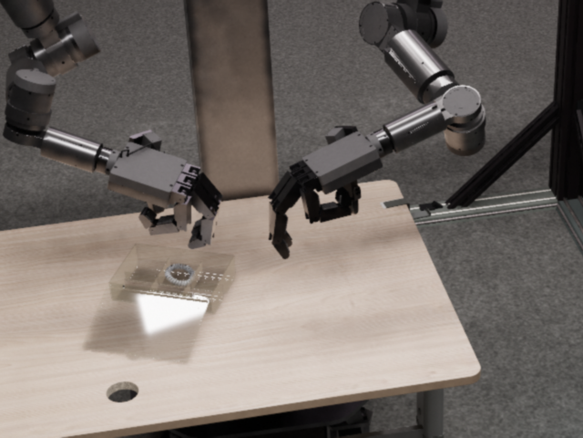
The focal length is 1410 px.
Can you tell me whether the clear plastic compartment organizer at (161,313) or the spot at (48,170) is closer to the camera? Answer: The clear plastic compartment organizer at (161,313)
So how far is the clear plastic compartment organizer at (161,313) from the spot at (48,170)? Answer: 1.81 meters
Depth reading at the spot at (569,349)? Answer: 3.19 meters
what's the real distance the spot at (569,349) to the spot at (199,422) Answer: 1.33 meters
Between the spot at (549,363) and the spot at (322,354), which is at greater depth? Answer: The spot at (549,363)
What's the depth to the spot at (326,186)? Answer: 2.17 meters
